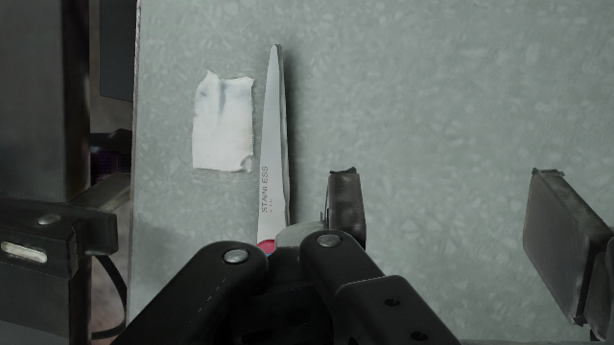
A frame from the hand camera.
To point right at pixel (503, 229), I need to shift 1.4 in to the right and 1.4 in down.
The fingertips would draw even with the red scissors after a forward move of 2.7 in.
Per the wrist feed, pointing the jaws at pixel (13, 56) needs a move up.
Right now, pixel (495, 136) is 2.6 in from the gripper tips.
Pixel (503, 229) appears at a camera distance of 9.4 in.
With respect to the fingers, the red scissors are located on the left.
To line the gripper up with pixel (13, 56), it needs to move 6.2 in to the left.
